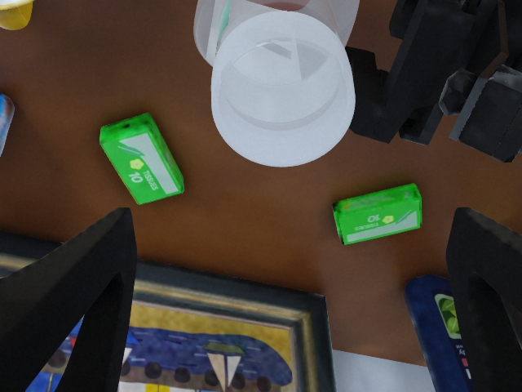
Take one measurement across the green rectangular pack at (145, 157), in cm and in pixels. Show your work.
Physical size ≈ 4.7 cm
Edge pixels: (117, 172), (167, 147)
Size in pixels = √((167 - 117)² + (172 - 147)²) = 56 px
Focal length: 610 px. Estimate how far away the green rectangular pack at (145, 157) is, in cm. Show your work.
Depth = focal length · physical size / size in pixels = 610 · 4.7 / 56 = 51.2 cm
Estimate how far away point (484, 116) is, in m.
0.210
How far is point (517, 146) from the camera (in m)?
0.208
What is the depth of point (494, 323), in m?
0.119
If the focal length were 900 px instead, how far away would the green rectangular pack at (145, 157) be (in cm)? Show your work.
Depth = focal length · physical size / size in pixels = 900 · 4.7 / 56 = 75.5 cm
